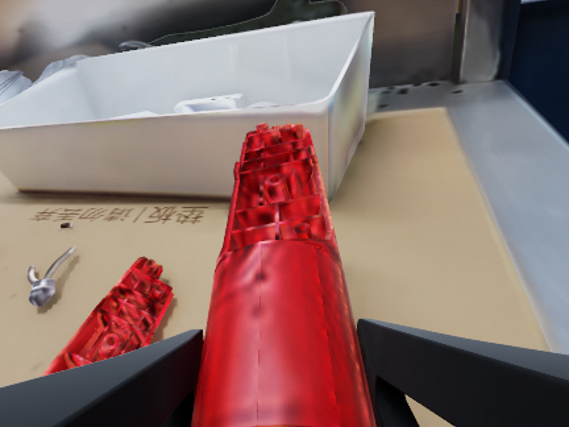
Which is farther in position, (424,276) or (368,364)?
(424,276)

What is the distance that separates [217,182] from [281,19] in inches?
10.94

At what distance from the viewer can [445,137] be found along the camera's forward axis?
1.166 feet

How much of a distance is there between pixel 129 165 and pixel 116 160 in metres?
0.012

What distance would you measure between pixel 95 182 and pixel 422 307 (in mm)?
297

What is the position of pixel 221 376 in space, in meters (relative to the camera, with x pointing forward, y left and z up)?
(0.067, 0.011, -0.029)

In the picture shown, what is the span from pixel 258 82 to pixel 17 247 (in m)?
0.283

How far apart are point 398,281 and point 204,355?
148 mm

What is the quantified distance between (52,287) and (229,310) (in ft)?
0.649

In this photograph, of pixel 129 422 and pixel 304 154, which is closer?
pixel 129 422

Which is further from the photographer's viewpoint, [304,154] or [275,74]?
[275,74]

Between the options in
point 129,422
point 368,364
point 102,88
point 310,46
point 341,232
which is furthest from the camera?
point 102,88

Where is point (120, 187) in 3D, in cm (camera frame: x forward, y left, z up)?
(33.7, 15.0, 2.4)

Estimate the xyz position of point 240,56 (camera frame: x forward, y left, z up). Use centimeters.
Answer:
(41.3, 4.9, 17.0)

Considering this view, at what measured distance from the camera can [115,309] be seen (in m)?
0.192

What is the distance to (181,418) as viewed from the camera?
7.2 centimetres

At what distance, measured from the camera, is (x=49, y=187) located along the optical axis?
371 millimetres

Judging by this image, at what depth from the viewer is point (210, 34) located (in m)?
0.513

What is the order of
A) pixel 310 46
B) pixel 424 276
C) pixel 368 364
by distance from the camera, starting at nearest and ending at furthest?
pixel 368 364 < pixel 424 276 < pixel 310 46

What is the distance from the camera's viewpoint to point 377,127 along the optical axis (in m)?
0.404

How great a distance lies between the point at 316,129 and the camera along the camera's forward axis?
24.1cm

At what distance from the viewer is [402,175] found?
0.305 meters

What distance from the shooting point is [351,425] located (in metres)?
0.062
